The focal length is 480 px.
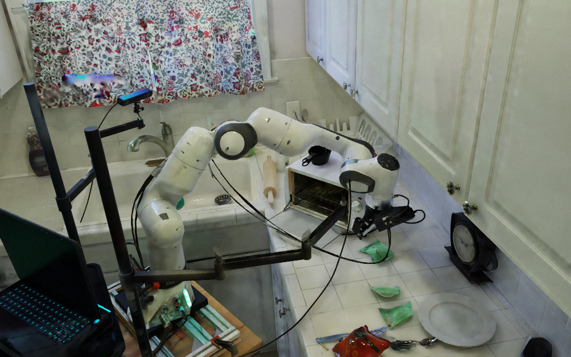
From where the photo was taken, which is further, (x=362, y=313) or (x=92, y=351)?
(x=362, y=313)

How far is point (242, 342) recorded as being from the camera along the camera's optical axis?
150.1cm

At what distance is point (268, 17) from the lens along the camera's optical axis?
7.324 feet

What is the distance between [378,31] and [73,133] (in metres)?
1.618

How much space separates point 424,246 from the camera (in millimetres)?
1694

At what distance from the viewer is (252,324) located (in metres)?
2.240

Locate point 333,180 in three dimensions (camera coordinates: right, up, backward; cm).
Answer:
(17.3, -0.7, -173.2)

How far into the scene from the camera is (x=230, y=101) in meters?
2.372

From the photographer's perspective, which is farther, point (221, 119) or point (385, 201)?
point (221, 119)

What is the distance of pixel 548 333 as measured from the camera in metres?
1.255

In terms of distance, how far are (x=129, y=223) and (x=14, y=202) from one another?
0.613 metres

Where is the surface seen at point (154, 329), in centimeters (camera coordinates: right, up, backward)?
(-40.8, -46.8, -148.0)

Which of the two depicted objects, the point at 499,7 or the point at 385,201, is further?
the point at 385,201

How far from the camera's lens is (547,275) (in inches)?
29.90

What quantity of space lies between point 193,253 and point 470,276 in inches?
43.16

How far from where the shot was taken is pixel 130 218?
6.393ft

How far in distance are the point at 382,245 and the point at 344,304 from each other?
0.311 meters
